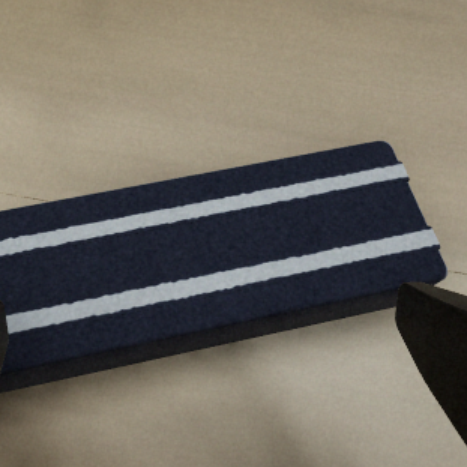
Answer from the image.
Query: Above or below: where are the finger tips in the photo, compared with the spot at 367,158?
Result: Below.
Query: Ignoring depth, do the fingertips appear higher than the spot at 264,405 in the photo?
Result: Yes.
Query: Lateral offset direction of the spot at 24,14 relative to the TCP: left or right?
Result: Left.
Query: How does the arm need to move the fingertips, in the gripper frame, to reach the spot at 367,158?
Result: Right 59mm, then up 22mm, then forward 61mm.
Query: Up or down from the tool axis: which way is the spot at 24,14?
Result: Up.
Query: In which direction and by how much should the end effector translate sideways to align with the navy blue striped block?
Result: Left 1mm.
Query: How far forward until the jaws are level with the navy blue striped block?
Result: 42mm.
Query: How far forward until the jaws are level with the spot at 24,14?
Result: 157mm.
